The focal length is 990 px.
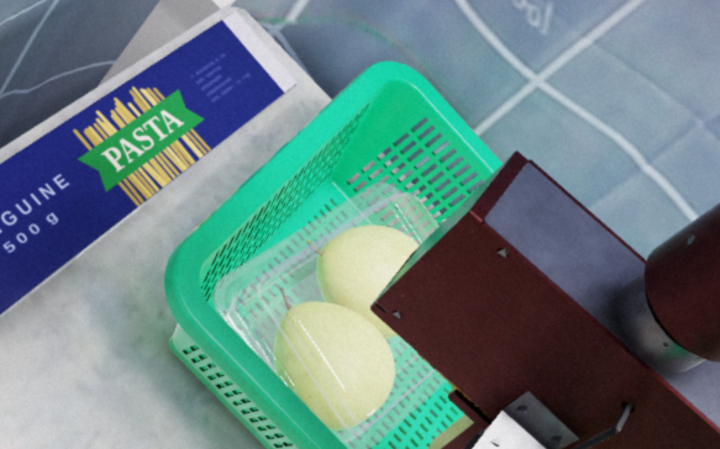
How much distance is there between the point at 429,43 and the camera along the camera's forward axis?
678mm

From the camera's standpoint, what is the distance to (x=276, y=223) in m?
0.64

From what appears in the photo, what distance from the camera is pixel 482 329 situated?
1.265ft

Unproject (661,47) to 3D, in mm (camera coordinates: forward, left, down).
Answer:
(596, -180, -106)

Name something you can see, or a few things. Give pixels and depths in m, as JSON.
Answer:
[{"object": "blue pasta box", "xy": [116, 163], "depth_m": 0.598}, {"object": "green plastic bin", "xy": [298, 181], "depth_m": 0.608}]

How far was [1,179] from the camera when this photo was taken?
21.78 inches

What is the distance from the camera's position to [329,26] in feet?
2.39

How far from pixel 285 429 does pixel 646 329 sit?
0.747 ft

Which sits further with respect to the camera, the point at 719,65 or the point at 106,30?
the point at 106,30

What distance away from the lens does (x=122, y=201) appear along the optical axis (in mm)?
591

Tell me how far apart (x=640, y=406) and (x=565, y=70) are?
0.32 m

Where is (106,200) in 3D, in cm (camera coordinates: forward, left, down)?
(58.5, 15.2, -1.4)

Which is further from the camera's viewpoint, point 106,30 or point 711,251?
point 106,30

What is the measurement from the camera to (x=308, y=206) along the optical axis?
690mm

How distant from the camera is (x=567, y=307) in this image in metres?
0.35

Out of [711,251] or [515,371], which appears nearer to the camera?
[711,251]

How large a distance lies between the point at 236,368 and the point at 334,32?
315mm

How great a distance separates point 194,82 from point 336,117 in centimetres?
11.0
